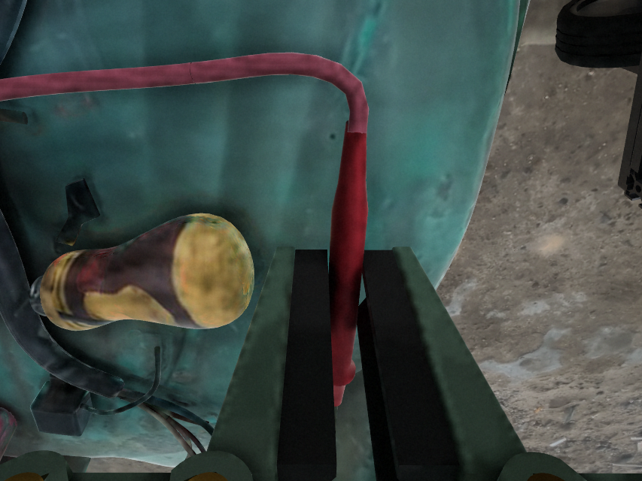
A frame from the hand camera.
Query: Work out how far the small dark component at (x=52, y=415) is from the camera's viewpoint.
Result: ~17.1 centimetres
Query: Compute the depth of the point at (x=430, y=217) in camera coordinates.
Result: ~12.3 centimetres
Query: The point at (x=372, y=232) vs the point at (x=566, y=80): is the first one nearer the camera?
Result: yep
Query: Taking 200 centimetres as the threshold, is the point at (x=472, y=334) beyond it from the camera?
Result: nope
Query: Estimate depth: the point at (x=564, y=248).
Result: ~68.8 centimetres
